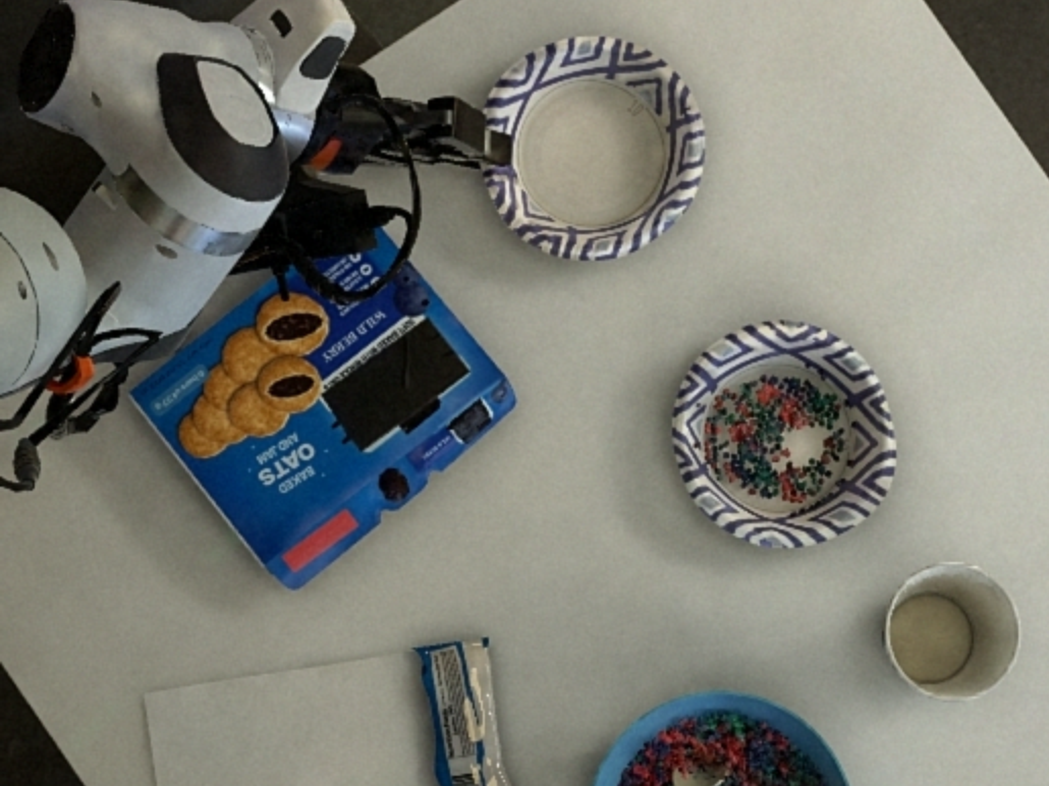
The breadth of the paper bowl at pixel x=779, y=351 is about 0.14 metres.
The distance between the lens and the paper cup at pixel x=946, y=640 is 2.31 metres.
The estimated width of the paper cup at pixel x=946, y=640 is 0.09 metres.
